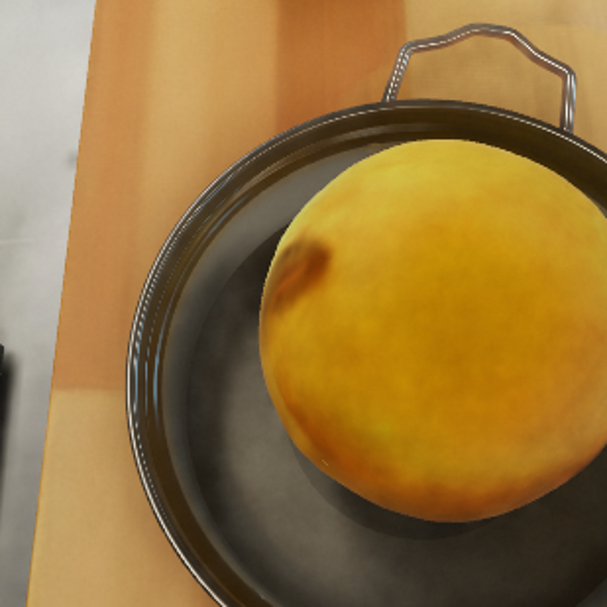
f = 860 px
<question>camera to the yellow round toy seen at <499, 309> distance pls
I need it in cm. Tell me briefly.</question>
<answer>The depth is 11.2 cm.</answer>
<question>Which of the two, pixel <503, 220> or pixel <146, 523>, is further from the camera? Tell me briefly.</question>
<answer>The more distant is pixel <146, 523>.</answer>
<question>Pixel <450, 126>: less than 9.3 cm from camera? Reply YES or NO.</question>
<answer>NO</answer>
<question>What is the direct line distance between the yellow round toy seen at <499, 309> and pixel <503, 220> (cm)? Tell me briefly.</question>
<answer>About 1.3 cm, straight-line.</answer>
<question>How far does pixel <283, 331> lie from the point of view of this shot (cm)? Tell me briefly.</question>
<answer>Looks like 12.4 cm.</answer>
